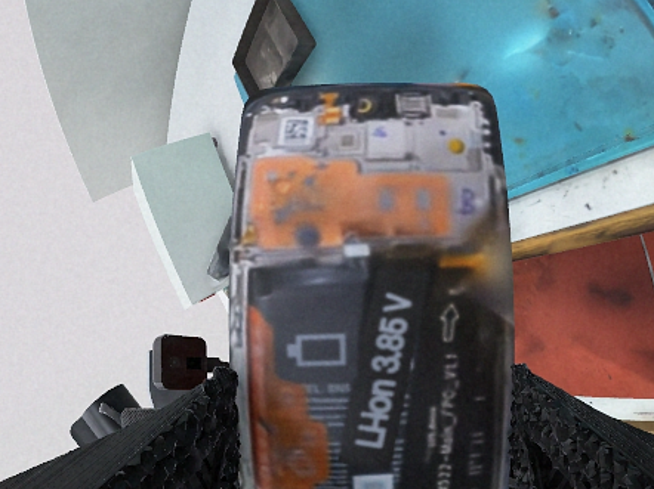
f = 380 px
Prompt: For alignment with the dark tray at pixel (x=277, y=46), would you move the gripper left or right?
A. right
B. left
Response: B. left

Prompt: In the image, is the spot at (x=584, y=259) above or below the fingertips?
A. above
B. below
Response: A. above

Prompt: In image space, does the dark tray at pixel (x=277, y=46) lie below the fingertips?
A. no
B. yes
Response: A. no

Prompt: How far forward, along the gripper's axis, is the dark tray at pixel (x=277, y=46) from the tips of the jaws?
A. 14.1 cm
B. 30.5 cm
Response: B. 30.5 cm

